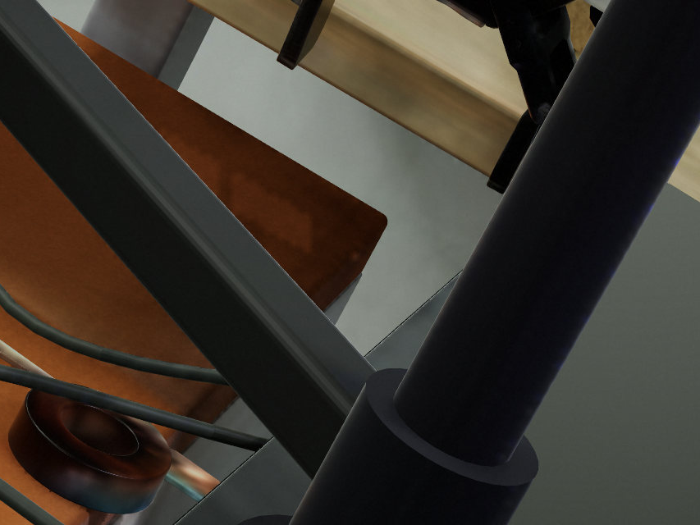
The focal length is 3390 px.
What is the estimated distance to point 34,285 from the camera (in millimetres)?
1520

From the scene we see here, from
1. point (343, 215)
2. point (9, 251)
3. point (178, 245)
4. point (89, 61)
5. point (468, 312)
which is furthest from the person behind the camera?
point (343, 215)

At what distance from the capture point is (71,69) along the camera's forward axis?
31.83 inches

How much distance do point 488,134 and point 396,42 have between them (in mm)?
51

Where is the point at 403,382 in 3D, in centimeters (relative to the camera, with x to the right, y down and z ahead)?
(1.1, 2.5, 71.1)

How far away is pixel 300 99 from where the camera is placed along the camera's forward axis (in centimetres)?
221.5

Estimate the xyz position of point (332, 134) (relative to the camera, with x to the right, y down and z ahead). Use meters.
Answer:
(-0.011, -0.084, 2.215)

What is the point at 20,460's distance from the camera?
1373 mm

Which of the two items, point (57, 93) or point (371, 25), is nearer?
point (57, 93)

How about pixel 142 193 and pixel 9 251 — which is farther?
pixel 9 251

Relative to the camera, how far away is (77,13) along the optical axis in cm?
224.3

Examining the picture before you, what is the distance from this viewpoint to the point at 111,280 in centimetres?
156.1

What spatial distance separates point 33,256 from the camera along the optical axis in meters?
1.54

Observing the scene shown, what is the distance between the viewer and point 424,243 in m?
2.22

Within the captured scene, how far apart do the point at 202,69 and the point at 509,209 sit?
1549 millimetres

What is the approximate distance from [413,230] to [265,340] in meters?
1.48

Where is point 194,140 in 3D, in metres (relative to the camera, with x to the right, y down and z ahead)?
(-0.080, -0.063, 1.747)

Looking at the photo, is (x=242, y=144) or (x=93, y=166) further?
(x=242, y=144)

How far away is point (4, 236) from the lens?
5.079 feet

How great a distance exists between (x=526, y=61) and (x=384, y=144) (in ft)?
3.23

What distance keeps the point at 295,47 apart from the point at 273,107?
37.51 inches

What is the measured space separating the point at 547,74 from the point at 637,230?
54.3 centimetres

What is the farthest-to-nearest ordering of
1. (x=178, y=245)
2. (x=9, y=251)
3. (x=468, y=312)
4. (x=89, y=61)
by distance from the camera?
(x=9, y=251) → (x=89, y=61) → (x=178, y=245) → (x=468, y=312)
